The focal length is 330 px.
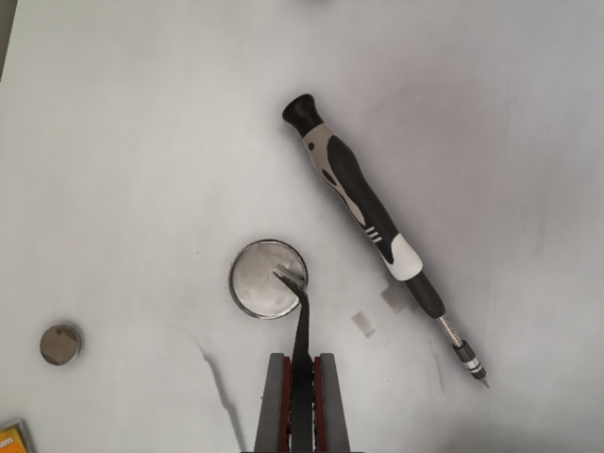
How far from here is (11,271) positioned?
0.546ft

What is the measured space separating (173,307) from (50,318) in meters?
0.062

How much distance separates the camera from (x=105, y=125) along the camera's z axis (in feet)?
0.559

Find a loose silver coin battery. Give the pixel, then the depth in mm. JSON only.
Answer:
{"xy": [66, 341], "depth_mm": 162}

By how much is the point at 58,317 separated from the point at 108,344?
0.096 ft

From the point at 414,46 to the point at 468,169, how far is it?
0.233 feet

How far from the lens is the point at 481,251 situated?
16.7 centimetres

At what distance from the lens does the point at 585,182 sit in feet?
0.556

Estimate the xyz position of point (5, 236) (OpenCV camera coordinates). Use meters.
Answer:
(-0.152, 0.005, 0.167)

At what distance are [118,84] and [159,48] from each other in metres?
0.029

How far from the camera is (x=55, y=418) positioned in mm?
163

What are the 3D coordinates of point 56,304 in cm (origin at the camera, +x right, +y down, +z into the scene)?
(-12.5, 4.0, 16.6)

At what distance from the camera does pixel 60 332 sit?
0.531 feet

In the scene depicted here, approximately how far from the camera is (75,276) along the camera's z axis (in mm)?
166

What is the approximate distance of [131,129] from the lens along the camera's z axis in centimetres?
17.0
